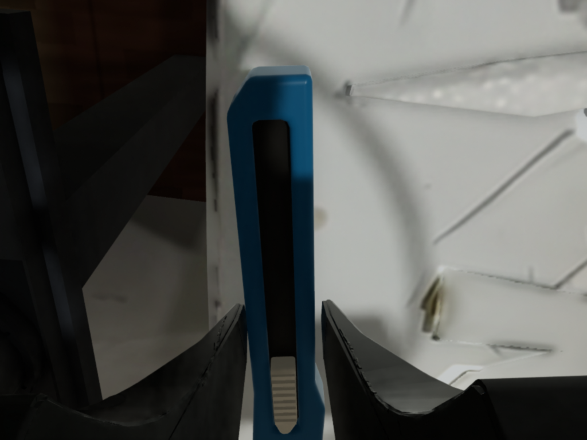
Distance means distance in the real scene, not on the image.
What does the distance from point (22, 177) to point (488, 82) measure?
0.493 feet

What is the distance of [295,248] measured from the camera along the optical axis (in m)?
0.12

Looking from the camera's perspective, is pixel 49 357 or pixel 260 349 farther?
pixel 49 357

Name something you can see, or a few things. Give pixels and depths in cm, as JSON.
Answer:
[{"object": "blue utility knife", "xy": [281, 260], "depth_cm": 12.6}]

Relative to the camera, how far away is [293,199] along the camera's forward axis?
0.370 ft

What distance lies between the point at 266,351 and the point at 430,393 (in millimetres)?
77

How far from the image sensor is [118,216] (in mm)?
282

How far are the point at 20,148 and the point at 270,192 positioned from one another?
3.45 inches

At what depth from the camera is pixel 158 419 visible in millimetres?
61

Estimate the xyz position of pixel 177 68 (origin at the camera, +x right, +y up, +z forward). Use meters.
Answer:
(-0.133, 0.174, 0.509)

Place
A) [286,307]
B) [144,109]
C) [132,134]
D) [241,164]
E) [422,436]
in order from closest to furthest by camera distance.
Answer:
[422,436]
[241,164]
[286,307]
[132,134]
[144,109]

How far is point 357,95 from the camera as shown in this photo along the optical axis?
0.444 feet

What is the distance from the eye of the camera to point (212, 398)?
9.3cm

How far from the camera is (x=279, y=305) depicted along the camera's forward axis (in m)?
0.13

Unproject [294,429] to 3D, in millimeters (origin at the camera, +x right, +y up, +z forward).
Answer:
(1, -75, 159)

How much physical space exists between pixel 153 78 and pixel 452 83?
15.32 inches

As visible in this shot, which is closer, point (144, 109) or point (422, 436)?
point (422, 436)

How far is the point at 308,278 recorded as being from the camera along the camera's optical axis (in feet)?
0.41
